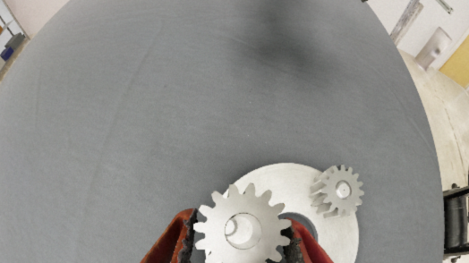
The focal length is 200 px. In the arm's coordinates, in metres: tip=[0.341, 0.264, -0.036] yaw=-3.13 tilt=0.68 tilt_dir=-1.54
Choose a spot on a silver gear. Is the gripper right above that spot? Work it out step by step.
Silver gear: pixel (324, 190)
Going straight down, the gripper lands at: (236, 226)
Gap right in the image: about 0.064 m
Gap up in the image: about 0.029 m
Image right, in the arm's axes = (cos(yaw), sin(yaw)) = (cos(-3.13), sin(-3.13)) = (-1.000, -0.012)
Image up, in the arm's axes = (-sin(yaw), cos(yaw)) = (0.012, -1.000)
Move = gap right * image right + gap up * image up = 0.064 * (-1.000, -0.012) + 0.029 * (0.012, -1.000) = (-0.064, -0.030) m
New position = tip + move = (0.341, 0.264) + (-0.064, -0.030) = (0.277, 0.234) m
Distance to move = sqrt((-0.064)^2 + (-0.030)^2) = 0.071 m
Lined up (within 0.02 m)? 0.071 >= 0.02, so no
